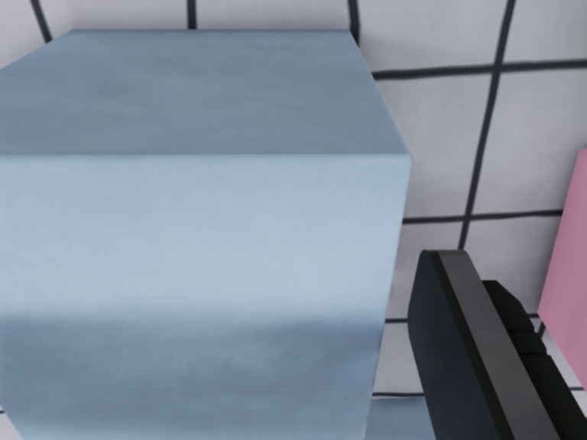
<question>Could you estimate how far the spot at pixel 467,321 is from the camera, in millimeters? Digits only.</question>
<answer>63</answer>
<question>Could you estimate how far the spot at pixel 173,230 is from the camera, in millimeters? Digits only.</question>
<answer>60</answer>
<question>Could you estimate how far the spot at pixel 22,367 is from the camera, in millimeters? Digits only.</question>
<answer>77</answer>
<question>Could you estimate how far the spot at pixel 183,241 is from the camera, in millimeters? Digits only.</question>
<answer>61</answer>
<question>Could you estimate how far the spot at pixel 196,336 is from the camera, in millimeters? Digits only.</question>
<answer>73</answer>
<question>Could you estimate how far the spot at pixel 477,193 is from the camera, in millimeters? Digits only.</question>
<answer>140</answer>
